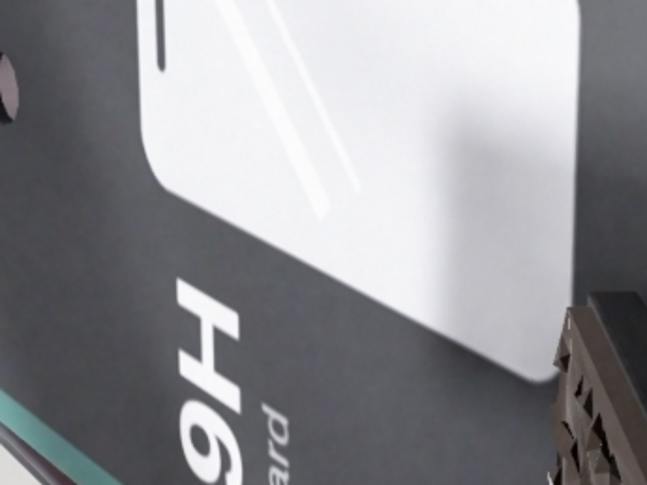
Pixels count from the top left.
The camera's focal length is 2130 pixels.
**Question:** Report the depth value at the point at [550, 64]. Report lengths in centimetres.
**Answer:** 18.4

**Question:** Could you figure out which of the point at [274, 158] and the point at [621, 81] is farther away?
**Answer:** point at [274, 158]

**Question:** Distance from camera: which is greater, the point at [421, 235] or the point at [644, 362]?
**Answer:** point at [421, 235]

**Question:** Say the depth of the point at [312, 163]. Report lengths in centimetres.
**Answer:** 21.9

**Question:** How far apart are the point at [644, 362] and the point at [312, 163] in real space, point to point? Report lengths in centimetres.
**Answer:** 6.6

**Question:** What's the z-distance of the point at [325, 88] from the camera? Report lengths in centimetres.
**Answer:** 21.5

